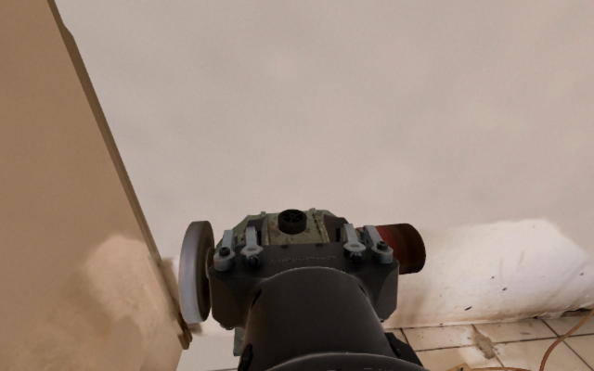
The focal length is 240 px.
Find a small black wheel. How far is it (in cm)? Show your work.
Position in the image: (295, 224)
Edges: (277, 221), (307, 221)
Apparent size = 307 − 277 = 30 px
Real size ≈ 4.0 cm
Distance = focal length × real size ÷ apparent size = 240 × 4.0 ÷ 30 = 32.0 cm
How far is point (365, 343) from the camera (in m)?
0.057
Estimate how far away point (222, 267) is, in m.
0.111
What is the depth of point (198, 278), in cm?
29.3
